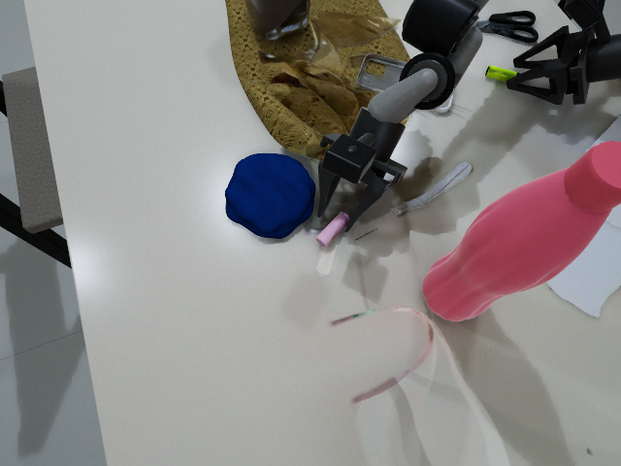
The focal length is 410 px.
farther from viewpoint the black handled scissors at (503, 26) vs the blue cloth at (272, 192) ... black handled scissors
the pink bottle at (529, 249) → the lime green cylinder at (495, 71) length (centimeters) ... 44.8
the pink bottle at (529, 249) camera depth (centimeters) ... 29.7
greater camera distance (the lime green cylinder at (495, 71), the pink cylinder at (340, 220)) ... lime green cylinder
